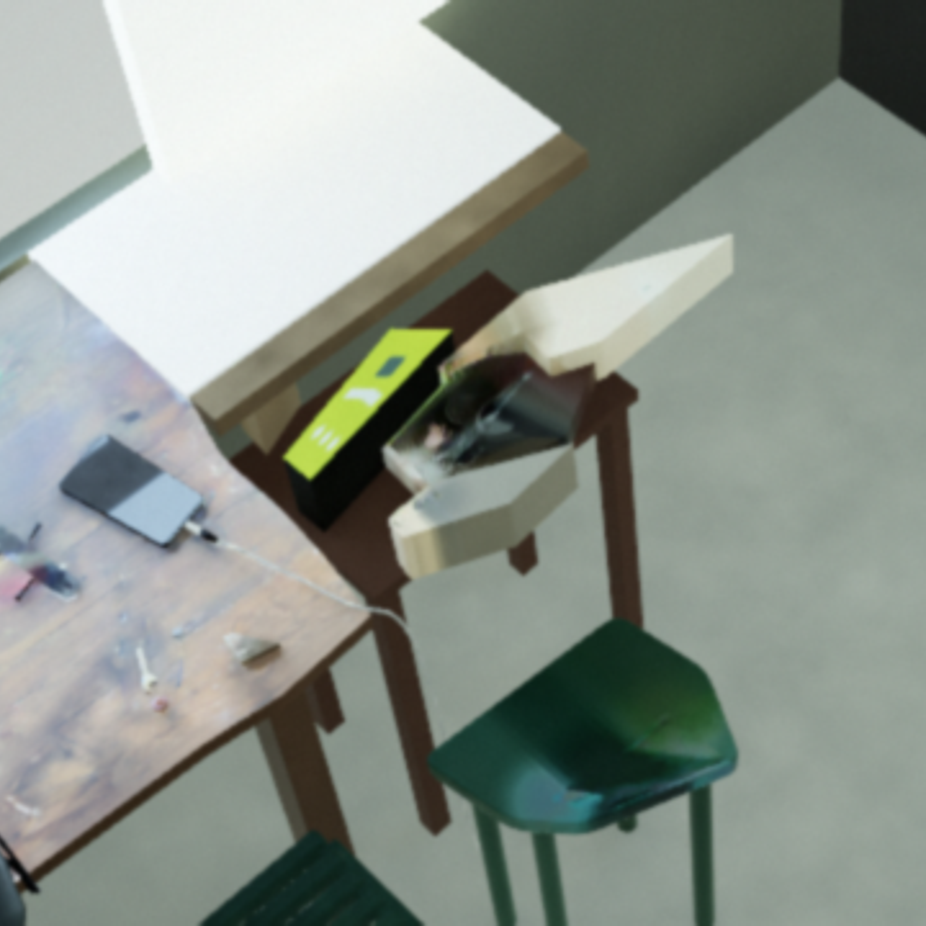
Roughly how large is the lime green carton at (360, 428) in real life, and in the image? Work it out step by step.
Physical size ≈ 26.3 cm
Edge pixels: (296, 506), (444, 329)
Apparent size = sqrt((444 - 296)^2 + (506 - 329)^2) = 231 px
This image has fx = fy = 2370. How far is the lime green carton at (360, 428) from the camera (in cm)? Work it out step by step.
Distance = focal length * physical size / apparent size = 2370 * 26.3 / 231 = 269.8 cm
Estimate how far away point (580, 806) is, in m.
2.66
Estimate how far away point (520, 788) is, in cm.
267.4
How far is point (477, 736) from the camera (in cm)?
271.3
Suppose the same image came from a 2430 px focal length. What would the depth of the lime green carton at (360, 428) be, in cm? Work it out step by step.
Distance = focal length * physical size / apparent size = 2430 * 26.3 / 231 = 276.7 cm
